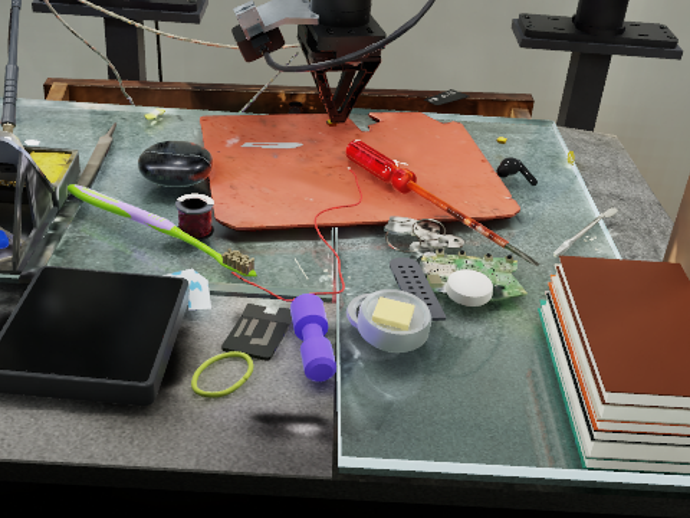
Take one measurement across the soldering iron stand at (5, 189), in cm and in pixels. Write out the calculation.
Physical size ≈ 10.7 cm
Edge pixels: (0, 273), (9, 132)
Size in the image = √((9 - 0)² + (273 - 132)²) = 141 px
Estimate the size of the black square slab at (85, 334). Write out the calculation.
Physical size ≈ 11.5 cm
Edge pixels: (3, 327), (173, 342)
Size in the image = √((173 - 3)² + (342 - 327)²) = 171 px
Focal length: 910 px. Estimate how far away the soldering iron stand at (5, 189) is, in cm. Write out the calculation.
Distance = focal length × physical size / size in the image = 910 × 10.7 / 141 = 69.1 cm
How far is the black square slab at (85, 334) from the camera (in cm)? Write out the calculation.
Distance = focal length × physical size / size in the image = 910 × 11.5 / 171 = 61.2 cm
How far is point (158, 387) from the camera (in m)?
0.601
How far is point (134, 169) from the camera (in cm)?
84.8
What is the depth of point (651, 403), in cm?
52.8
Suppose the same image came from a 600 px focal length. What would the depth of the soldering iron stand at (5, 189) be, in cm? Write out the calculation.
Distance = focal length × physical size / size in the image = 600 × 10.7 / 141 = 45.5 cm
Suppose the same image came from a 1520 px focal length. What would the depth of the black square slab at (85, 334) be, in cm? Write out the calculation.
Distance = focal length × physical size / size in the image = 1520 × 11.5 / 171 = 102.2 cm
